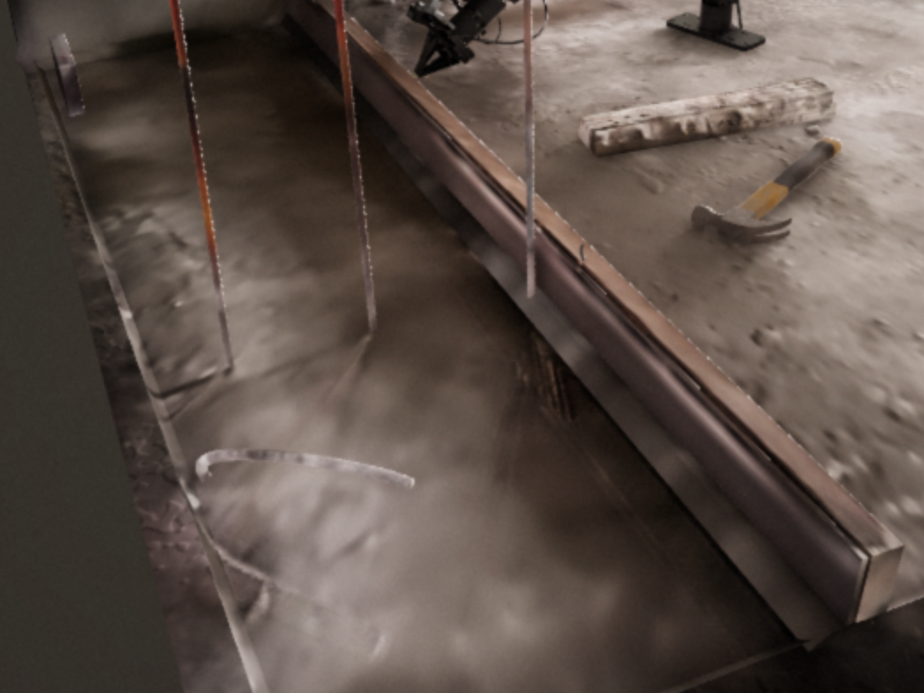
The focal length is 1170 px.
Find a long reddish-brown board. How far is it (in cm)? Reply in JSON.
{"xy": [856, 568], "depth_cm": 104.7}
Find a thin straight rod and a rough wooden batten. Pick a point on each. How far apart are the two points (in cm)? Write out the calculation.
Thin straight rod: pixel (528, 62), depth ≈ 141.0 cm
Rough wooden batten: pixel (667, 129), depth ≈ 194.2 cm
Offset in the image plane ≈ 29.6 cm
Depth offset = 194.2 - 141.0 = 53.2 cm
Total distance = √(offset in the image plane² + depth offset²) = √(29.6² + 53.2²) = 60.9 cm
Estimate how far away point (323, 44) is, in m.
2.337
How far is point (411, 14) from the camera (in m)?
2.135
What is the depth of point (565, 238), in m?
1.529
